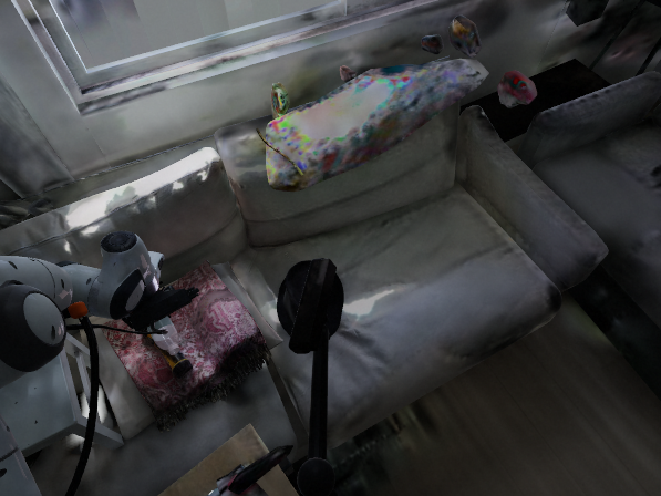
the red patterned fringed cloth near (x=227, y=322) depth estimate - 4 feet
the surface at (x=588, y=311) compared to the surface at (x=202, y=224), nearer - The surface at (x=202, y=224)
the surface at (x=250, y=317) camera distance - 4 feet
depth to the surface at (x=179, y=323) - 4 feet
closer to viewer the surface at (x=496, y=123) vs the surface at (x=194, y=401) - The surface at (x=194, y=401)
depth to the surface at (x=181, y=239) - 5 feet
